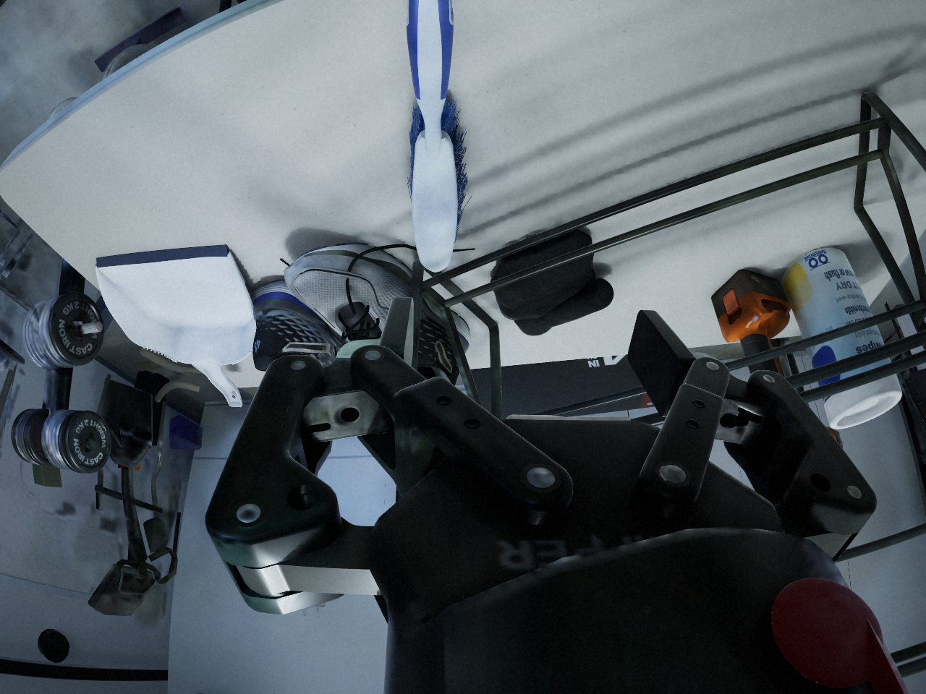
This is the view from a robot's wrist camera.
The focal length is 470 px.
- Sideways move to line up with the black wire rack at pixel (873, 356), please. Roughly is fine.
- Best guess: 24 cm right.
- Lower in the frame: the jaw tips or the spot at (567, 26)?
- In the frame, the jaw tips appear lower than the spot at (567, 26).
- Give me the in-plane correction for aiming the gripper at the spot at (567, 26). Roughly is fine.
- 6 cm right and 14 cm up in the gripper's own frame.
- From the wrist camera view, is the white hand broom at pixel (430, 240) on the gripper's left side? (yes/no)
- yes
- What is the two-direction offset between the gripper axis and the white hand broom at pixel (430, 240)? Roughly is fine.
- The in-plane displacement from the gripper axis to the white hand broom at pixel (430, 240) amounts to 5 cm left and 4 cm down.
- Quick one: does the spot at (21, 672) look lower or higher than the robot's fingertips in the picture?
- The spot at (21, 672) is lower in the picture.
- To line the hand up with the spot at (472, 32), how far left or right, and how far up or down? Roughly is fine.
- The offset is 1 cm left and 13 cm up.
